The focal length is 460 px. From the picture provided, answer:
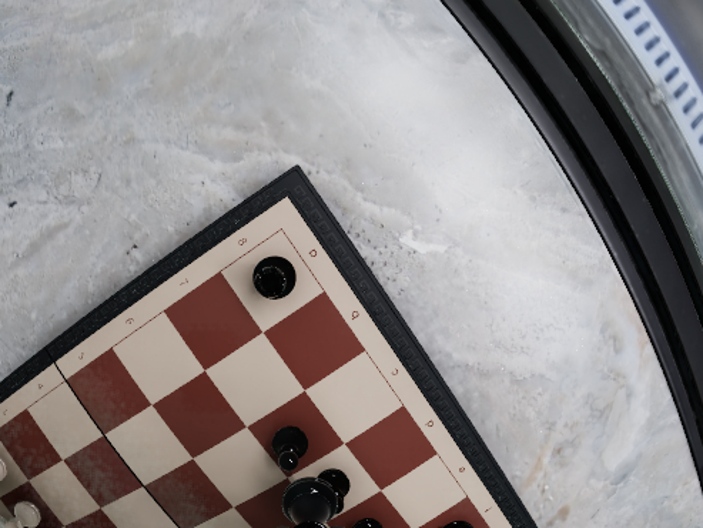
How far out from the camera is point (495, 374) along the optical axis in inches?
8.64

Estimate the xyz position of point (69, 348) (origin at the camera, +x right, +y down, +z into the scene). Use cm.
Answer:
(-12.7, 4.0, 18.1)

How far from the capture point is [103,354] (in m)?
0.184

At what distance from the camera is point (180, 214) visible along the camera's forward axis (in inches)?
7.94

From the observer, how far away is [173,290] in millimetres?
186

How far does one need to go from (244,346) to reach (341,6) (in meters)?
0.167

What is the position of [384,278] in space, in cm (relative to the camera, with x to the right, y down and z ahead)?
(1.5, 0.7, 21.2)

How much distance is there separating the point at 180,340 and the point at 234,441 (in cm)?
5.1

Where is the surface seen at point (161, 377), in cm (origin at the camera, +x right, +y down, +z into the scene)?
(-8.2, 5.1, 18.7)

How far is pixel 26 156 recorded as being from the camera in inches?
7.55

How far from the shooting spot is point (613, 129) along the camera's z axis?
8.93 inches

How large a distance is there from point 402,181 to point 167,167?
0.360 feet

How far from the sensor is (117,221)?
199mm

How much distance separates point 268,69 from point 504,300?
0.158 m

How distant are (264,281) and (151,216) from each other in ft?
0.247

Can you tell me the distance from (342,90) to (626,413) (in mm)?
237

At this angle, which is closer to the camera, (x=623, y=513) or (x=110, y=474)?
(x=110, y=474)

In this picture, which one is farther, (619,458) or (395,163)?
(619,458)

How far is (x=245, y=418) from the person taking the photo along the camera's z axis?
0.628 feet

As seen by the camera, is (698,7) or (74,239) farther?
(698,7)

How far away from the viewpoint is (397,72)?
0.683 feet
